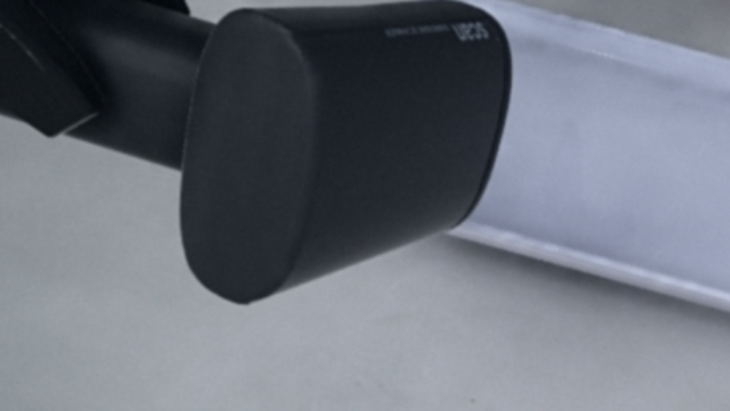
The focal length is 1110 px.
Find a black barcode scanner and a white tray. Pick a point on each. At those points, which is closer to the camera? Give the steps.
Black barcode scanner: pixel (399, 150), depth ≈ 28.4 cm
White tray: pixel (716, 219), depth ≈ 51.0 cm
Compare the depths: 28.4 < 51.0
Answer: black barcode scanner
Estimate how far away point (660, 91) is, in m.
0.584
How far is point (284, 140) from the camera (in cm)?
25.6
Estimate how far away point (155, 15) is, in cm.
29.1
